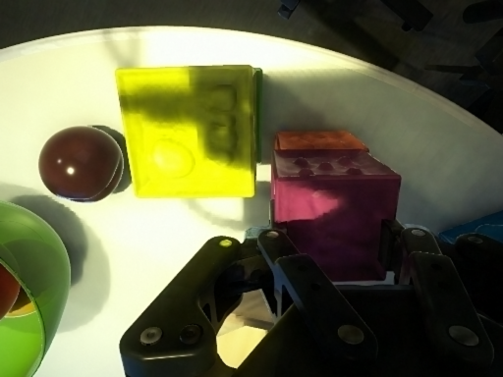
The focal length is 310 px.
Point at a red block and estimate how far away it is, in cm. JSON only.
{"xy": [346, 140], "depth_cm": 21.1}
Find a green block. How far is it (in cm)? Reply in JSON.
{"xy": [258, 112], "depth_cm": 17.7}
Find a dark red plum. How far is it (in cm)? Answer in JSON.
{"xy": [74, 176], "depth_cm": 19.6}
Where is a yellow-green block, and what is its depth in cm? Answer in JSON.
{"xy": [168, 108], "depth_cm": 12.8}
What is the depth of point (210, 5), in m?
1.14
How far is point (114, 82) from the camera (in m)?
0.22
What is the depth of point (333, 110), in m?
0.23
